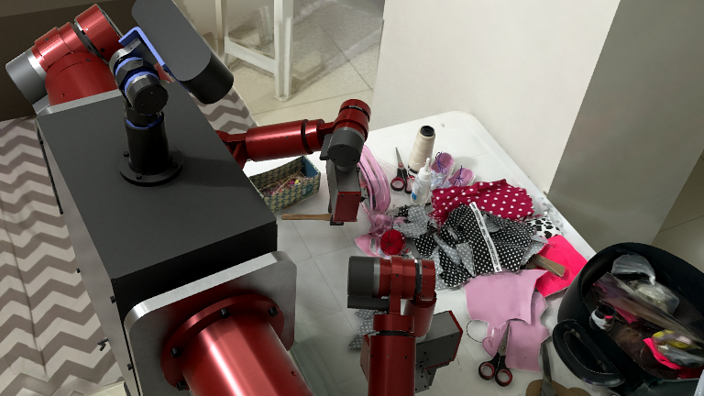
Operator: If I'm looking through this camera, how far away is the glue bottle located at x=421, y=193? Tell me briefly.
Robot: Looks like 1.60 m.
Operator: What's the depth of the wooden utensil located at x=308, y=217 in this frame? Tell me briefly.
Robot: It's about 1.50 m away.
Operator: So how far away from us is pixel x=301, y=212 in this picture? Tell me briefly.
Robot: Roughly 1.57 m from the viewpoint.
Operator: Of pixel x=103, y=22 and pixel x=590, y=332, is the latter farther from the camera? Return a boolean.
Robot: True
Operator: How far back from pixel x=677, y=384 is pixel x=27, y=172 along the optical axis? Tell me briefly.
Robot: The gap is 1.35 m.
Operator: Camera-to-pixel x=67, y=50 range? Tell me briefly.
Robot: Roughly 1.09 m from the viewpoint.
